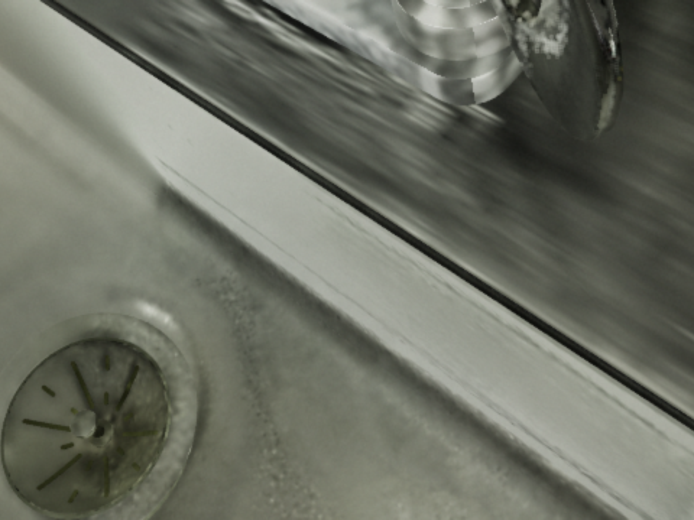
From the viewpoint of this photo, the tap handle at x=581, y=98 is 140 millimetres away.
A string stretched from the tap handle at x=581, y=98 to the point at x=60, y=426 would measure 348 millimetres.
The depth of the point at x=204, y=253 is 415 millimetres.
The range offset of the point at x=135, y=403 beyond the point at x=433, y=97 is 164 millimetres.
